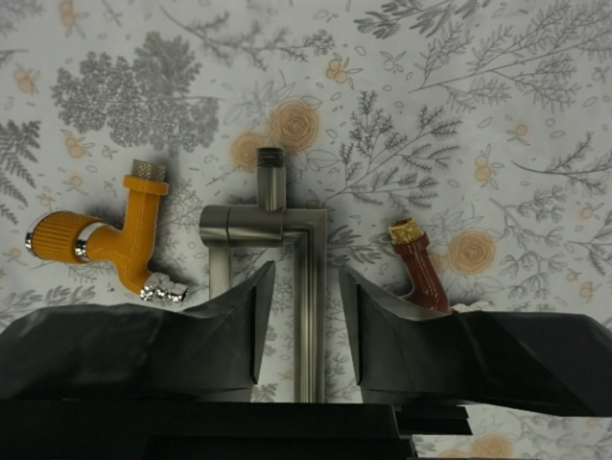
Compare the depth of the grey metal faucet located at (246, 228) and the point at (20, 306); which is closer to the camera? The grey metal faucet located at (246, 228)
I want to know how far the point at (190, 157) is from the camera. Roughly 16.8 cm
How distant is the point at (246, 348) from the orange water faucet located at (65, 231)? Roughly 15.5 cm
